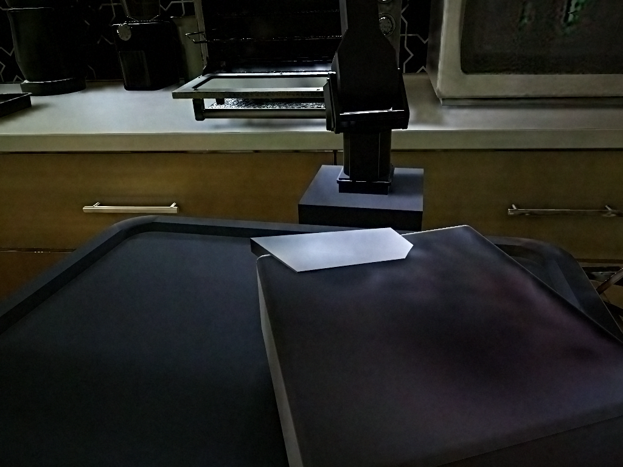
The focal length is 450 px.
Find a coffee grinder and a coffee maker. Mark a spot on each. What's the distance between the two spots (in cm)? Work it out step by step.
Coffee grinder: pixel (142, 47), depth ~ 119.8 cm
Coffee maker: pixel (38, 30), depth ~ 118.8 cm
Difference across the image ~ 27.0 cm
Depth difference = 119.8 - 118.8 = 1.0 cm
Distance = sqrt(difference across the image**2 + depth difference**2) = sqrt(27.0**2 + 1.0**2) = 27.0 cm
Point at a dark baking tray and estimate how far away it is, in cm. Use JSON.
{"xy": [12, 100], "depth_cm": 103.8}
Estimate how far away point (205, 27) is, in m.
0.951
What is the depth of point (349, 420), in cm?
12.7
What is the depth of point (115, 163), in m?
0.873
